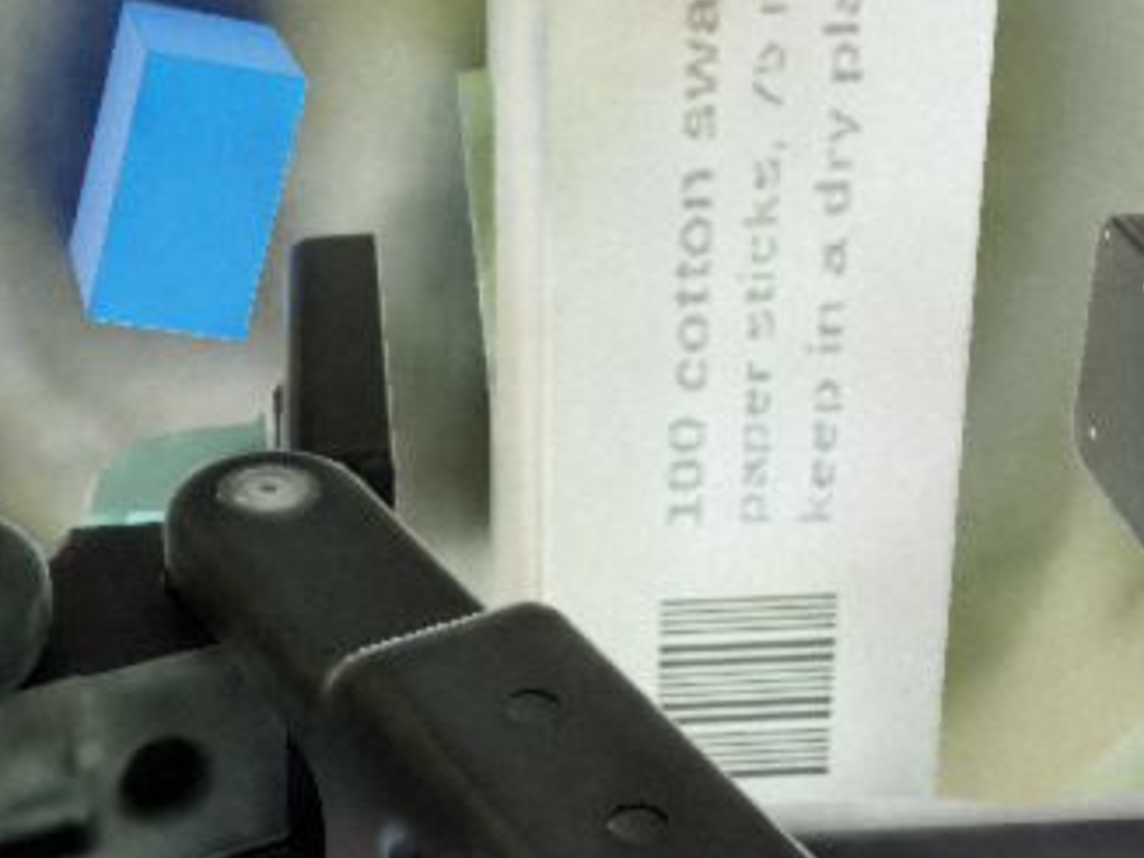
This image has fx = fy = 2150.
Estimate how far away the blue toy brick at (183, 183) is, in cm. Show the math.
Actual span ≈ 3.2 cm
Edges: (151, 328), (220, 18)
Span in pixels = sqrt((220 - 151)^2 + (328 - 18)^2) = 318 px
Distance = focal length * actual span / span in pixels = 2150 * 3.2 / 318 = 21.6 cm
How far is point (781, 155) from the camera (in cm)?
17.6
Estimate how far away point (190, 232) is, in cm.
21.0
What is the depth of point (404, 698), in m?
0.096
